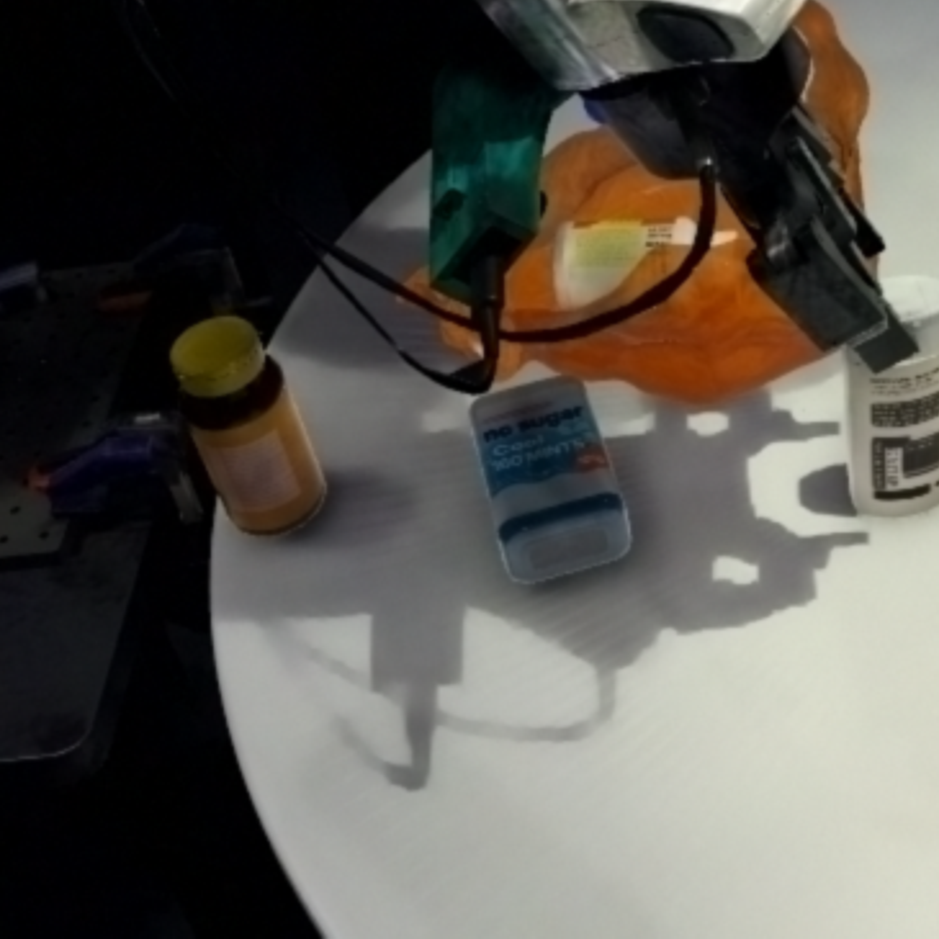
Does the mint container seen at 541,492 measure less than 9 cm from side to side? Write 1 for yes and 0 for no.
1
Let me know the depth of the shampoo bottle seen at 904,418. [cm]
62.8
